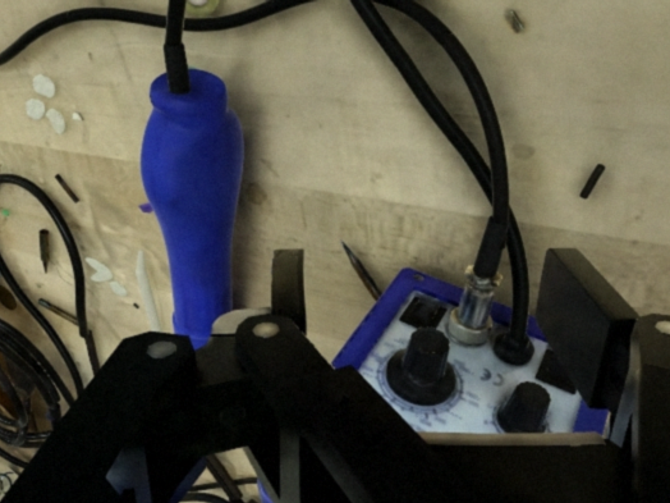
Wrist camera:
Prompt: How far off is the heat gun at <193, 126> from the fingertips in each gripper direction?
Options: 3.0 in right, 0.4 in up and 4.8 in forward | 3.0 in left, 0.4 in up and 4.8 in forward
Response: 3.0 in left, 0.4 in up and 4.8 in forward

Prompt: How far must the end effector travel sideways and vertically to aim directly at the black cable at <449, 122>?
Options: 1.0 in left and 0.7 in up | 1.0 in right and 0.7 in up
Response: 1.0 in right and 0.7 in up

Prompt: Relative to where the hand is now, is the spot at <78, 196> left or right?
Options: right | left
Response: left

Prompt: I need the approach-axis distance from the fingertips to the black cable at <449, 122>.
Options: 3.9 in | 6.9 in | 2.2 in | 12.3 in
Response: 3.9 in

